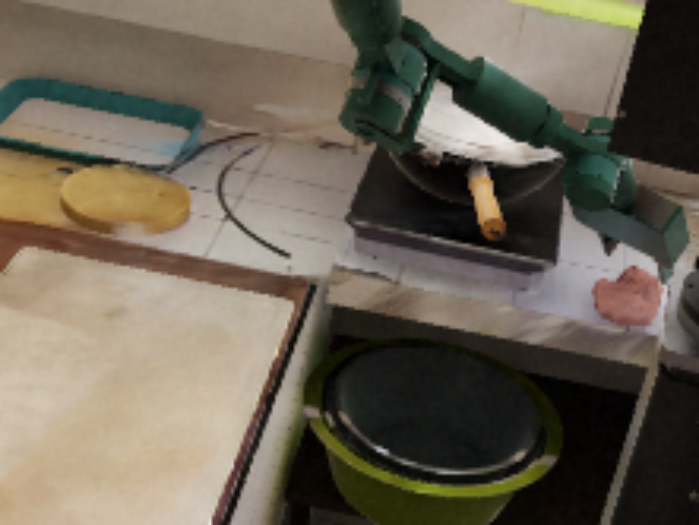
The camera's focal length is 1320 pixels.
> From the round yellow chopping board near (128,210), how far is the black wok near (498,181)? Use m.
0.51m.
> what is distance of the black wok near (498,181) to the camera
Use m.
1.73m.
> Roughly how far is the teal basket near (45,90) from the beige cutting board near (86,504) in the actual scene? Use m.
1.03m.
> depth from camera for the round yellow chopping board near (128,210)
Use m.
1.82m.
> Compare the beige cutting board near (86,504) with the green basin near (472,513): which one is closer to the camera?
The beige cutting board.
> what is distance of the spot at (210,475) to the camera
Use m.
1.33m.
> please estimate depth for the teal basket near (45,90)
Use m.
2.14m.
